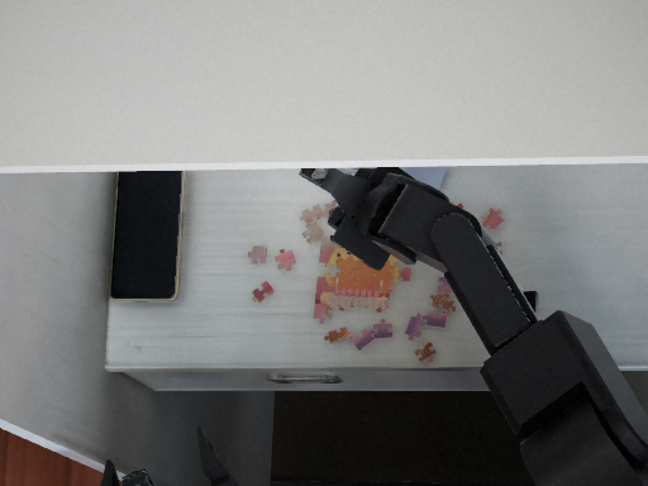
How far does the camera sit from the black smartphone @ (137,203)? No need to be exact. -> 2.7 m
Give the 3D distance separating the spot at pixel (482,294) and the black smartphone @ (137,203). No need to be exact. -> 0.5 m
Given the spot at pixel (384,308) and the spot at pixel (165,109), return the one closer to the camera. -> The spot at pixel (165,109)
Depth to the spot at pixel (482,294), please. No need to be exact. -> 2.4 m
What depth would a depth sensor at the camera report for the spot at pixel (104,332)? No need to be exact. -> 2.7 m
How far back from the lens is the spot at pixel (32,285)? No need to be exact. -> 2.5 m
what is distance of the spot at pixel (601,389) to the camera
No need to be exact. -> 2.3 m
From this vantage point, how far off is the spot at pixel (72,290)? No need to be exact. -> 2.6 m
